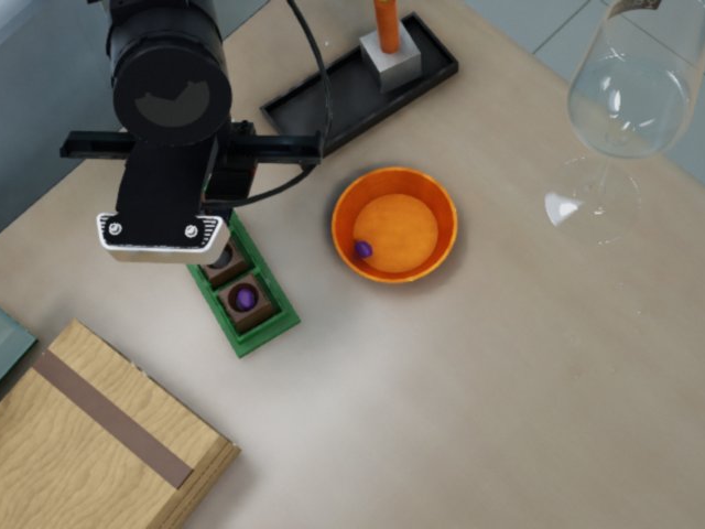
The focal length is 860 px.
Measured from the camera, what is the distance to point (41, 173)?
4.009 feet

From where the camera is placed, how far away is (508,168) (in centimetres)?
68.2

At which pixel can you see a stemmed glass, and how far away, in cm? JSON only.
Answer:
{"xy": [611, 83], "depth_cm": 47.0}

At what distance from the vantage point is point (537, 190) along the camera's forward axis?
67.2 cm

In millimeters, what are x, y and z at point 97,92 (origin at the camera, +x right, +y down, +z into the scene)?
(-355, -240, 1204)

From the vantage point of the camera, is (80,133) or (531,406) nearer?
(80,133)

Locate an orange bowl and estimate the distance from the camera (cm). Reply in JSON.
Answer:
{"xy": [418, 216], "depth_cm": 67.0}

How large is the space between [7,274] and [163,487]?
0.248 meters

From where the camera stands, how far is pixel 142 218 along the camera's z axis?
0.503 meters

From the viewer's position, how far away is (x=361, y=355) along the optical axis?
640mm

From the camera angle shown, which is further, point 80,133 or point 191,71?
point 80,133

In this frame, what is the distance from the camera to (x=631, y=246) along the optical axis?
648 millimetres

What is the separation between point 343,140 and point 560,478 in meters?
0.309

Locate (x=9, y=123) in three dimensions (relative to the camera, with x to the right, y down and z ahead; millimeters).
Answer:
(-439, -180, 1111)

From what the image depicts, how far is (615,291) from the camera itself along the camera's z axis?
2.091ft

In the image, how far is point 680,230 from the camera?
64.9 centimetres

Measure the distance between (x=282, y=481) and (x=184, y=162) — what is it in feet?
0.790

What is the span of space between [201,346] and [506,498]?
251 mm

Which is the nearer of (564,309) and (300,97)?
(564,309)
